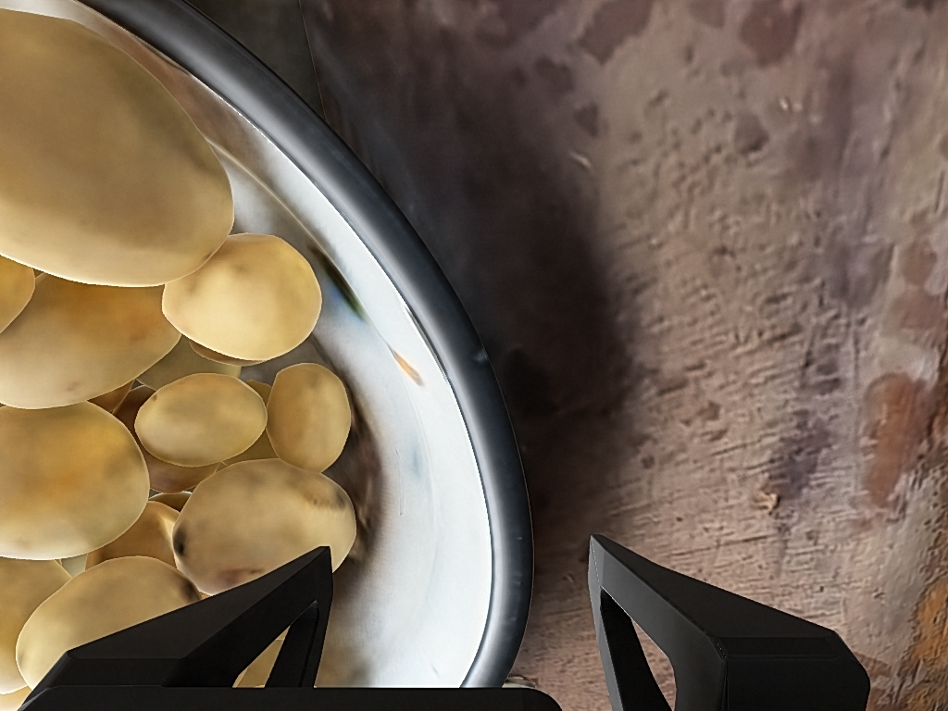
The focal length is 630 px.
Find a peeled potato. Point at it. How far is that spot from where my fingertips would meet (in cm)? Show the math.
Where the fingertips would meet: at (460, 562), depth ≈ 16.3 cm
Peeled potato: at (253, 284), depth ≈ 21.9 cm
Forward = object depth - fingertip depth = 21.9 - 16.3 = 5.6 cm
Right of the fingertips ≈ -7.3 cm
Down from the fingertips ≈ -7.8 cm
Straight-line distance = sqrt(forward^2 + right^2 + down^2) = sqrt(5.6^2 + (-7.3)^2 + (-7.8)^2) = 12.1 cm
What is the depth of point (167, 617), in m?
0.104
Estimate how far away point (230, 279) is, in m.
0.218
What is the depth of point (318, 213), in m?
0.224
